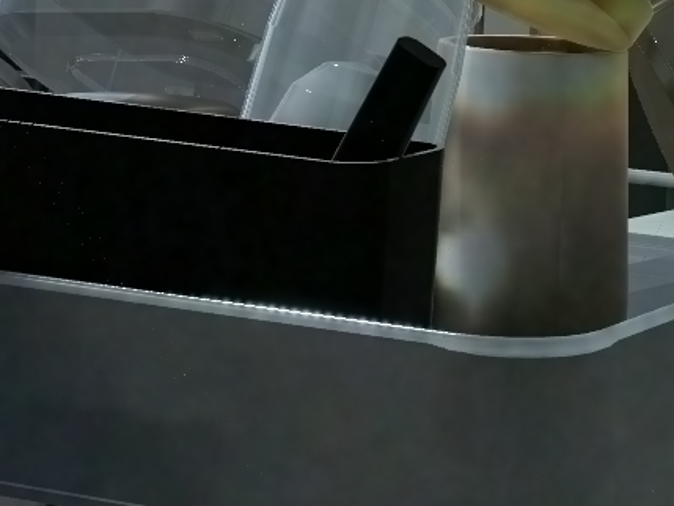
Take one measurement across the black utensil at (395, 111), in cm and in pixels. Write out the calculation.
Actual size ≈ 1.6 cm
Edges: (366, 96), (417, 123)
Apparent size = √((417 - 366)² + (123 - 96)²) = 58 px
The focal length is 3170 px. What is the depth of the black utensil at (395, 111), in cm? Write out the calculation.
Distance = focal length × actual size / apparent size = 3170 × 1.6 / 58 = 87.4 cm
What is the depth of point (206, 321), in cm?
85.0
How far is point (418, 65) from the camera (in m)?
0.840
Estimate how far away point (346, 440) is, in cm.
83.2
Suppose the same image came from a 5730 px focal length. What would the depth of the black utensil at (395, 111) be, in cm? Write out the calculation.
Distance = focal length × actual size / apparent size = 5730 × 1.6 / 58 = 158.1 cm
